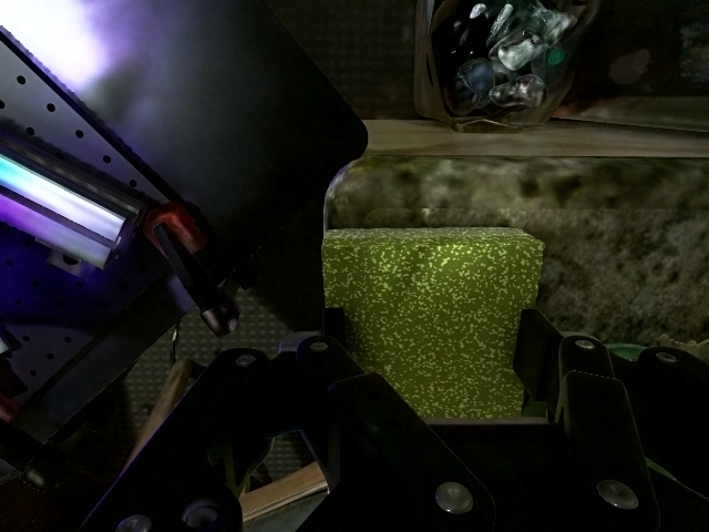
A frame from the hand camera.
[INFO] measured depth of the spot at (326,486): 72 centimeters.
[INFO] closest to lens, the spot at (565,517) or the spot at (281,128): The spot at (565,517).
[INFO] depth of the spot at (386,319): 15 centimeters.
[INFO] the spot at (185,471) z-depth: 8 centimeters.
